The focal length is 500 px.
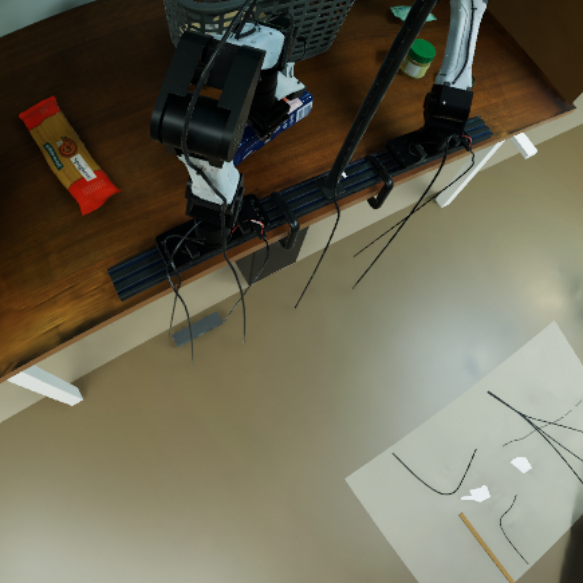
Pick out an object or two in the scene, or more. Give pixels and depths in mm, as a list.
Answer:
- spaghetti pasta packet (59,149): 889 mm

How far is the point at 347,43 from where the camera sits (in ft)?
3.68

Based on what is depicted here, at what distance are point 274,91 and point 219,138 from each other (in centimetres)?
33.9

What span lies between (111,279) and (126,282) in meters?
0.03

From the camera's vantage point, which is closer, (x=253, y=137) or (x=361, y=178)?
(x=253, y=137)

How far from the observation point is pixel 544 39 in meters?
1.15

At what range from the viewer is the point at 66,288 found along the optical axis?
0.84 m

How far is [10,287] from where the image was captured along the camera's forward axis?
82.4cm

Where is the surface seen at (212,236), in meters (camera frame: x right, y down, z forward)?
(-0.132, -0.090, 0.816)

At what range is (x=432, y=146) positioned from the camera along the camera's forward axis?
968mm

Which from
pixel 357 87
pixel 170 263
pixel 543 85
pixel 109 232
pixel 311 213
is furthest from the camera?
pixel 543 85

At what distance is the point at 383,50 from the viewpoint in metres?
1.13

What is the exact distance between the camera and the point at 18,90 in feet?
3.13

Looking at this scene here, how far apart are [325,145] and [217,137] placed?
56.4 centimetres

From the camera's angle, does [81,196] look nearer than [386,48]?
Yes

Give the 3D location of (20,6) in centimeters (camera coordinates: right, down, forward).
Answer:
(-69.2, -67.2, 95.4)

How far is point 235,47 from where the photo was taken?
1.586 feet

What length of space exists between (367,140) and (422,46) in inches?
11.44
